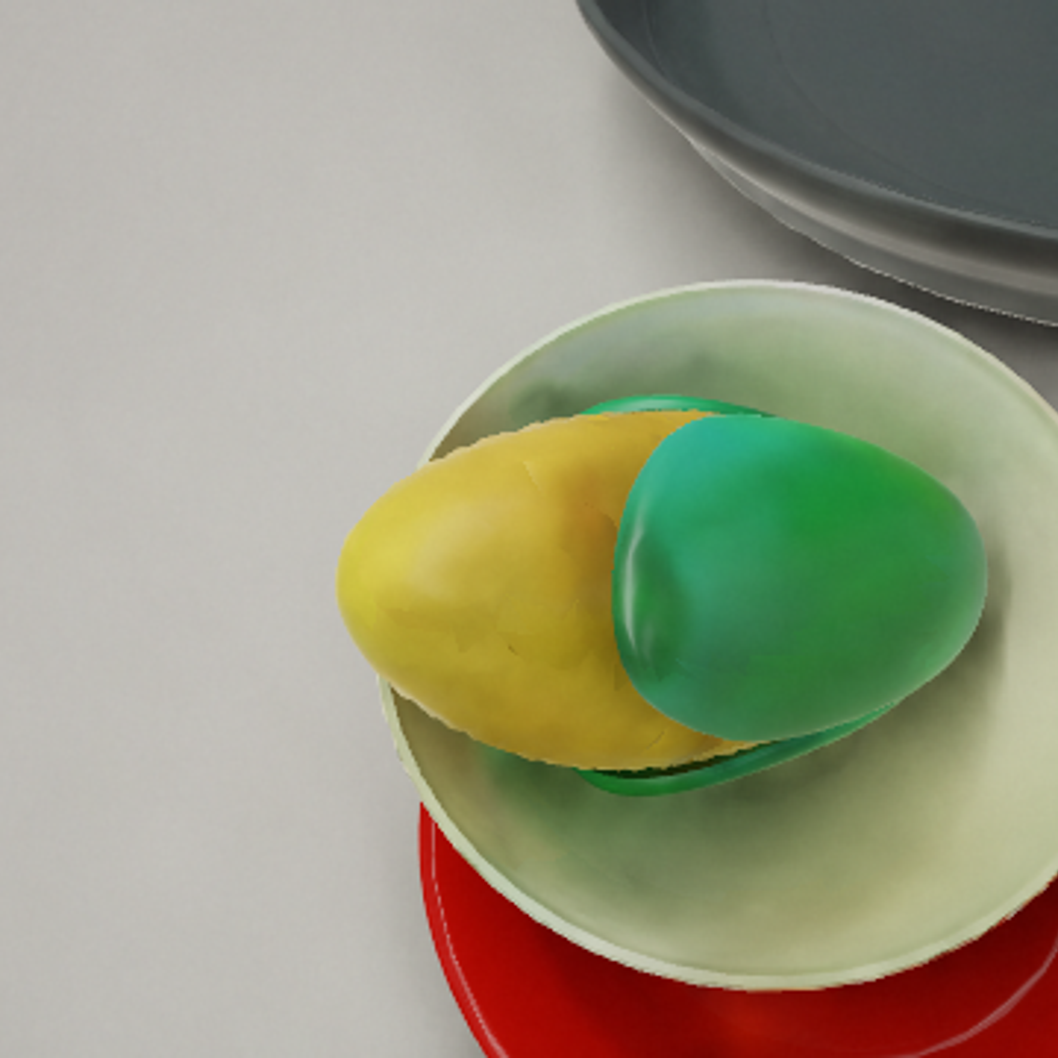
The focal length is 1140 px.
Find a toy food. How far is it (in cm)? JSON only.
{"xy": [653, 598], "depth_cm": 9.5}
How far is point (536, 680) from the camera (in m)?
0.10
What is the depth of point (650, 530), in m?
0.10
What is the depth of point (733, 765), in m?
0.12
